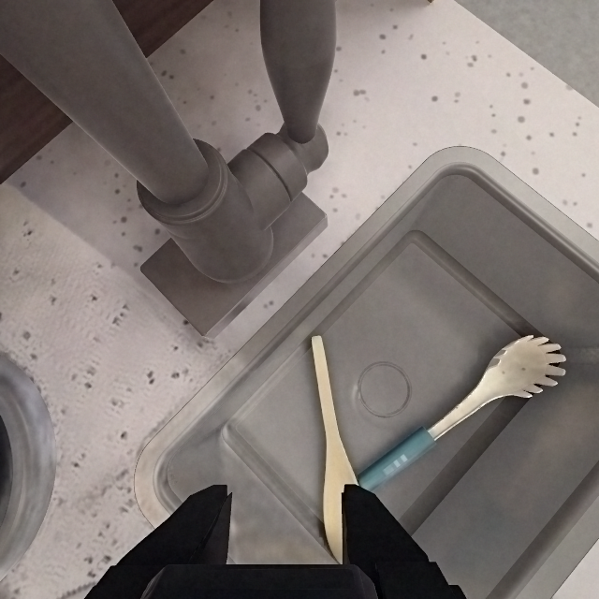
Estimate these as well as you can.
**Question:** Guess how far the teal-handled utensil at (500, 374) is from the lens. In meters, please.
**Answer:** 0.207

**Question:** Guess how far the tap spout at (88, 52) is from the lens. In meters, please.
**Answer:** 0.041

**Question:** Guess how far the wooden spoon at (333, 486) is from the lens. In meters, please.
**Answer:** 0.196

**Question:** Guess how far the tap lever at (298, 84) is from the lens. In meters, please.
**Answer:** 0.083

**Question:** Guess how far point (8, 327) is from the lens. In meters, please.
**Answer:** 0.157

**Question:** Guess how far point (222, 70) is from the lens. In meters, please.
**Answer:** 0.175

